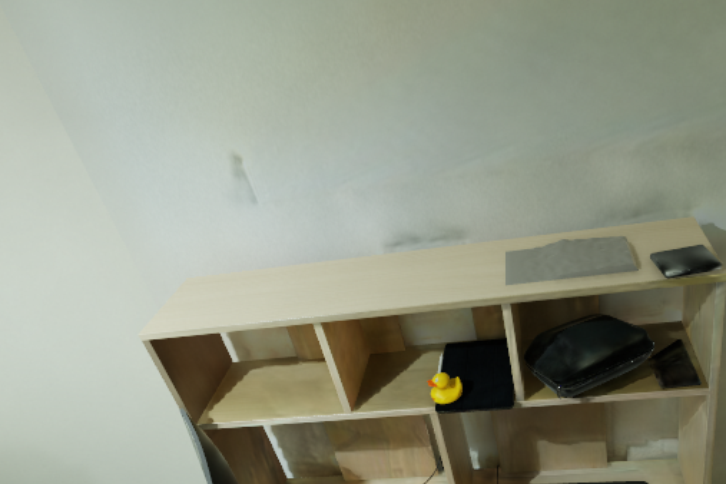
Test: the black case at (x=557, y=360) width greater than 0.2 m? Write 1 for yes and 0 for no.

1

